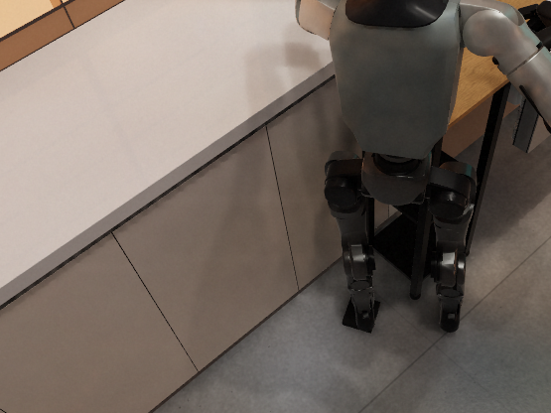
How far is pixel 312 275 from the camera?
74.11 inches

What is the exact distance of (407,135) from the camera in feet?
3.475

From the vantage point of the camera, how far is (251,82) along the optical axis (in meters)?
1.292

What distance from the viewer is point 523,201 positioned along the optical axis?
2033mm

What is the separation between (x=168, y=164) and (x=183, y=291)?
406mm

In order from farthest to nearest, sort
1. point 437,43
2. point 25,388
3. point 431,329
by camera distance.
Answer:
point 431,329
point 25,388
point 437,43

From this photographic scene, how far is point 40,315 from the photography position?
1.175 m

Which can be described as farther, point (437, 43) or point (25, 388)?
point (25, 388)

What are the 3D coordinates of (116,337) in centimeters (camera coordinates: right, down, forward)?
(-37.6, 30.9, 138.8)

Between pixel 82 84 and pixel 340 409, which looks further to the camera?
pixel 340 409

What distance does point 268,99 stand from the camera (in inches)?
49.33

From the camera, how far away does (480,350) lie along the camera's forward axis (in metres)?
1.740

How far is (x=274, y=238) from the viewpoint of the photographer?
5.244 ft

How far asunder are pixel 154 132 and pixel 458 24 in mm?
634

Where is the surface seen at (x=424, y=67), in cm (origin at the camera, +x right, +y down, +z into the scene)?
(23.0, -21.5, 93.2)

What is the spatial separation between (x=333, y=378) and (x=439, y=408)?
12.02 inches

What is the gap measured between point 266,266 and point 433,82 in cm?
84.2

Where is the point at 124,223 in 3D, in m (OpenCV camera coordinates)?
(-0.303, 0.035, 1.183)

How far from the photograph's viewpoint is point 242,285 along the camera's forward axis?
5.357 feet

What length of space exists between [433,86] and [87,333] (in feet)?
2.924

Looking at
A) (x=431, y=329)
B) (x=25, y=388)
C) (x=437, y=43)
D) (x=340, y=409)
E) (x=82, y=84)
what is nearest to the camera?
(x=437, y=43)

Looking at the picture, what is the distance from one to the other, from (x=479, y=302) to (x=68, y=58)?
1.361 m

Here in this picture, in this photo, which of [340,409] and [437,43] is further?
[340,409]
